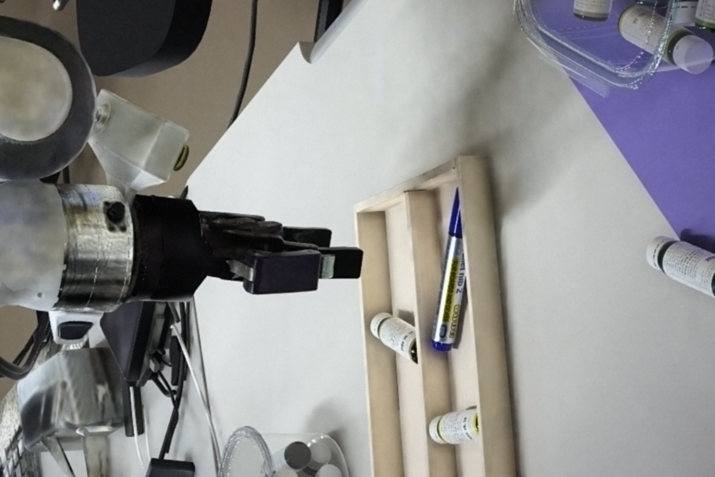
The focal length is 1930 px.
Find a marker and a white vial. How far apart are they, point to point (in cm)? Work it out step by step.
Marker: pixel (454, 264), depth ≈ 143.8 cm
White vial: pixel (692, 261), depth ≈ 115.4 cm
Difference across the image ≈ 12.3 cm
Depth difference = 143.8 − 115.4 = 28.4 cm
Distance = √(difference across the image² + depth difference²) = √(12.3² + 28.4²) = 30.9 cm
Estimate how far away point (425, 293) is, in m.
1.476
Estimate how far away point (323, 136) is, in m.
1.692
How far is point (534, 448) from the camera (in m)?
1.361
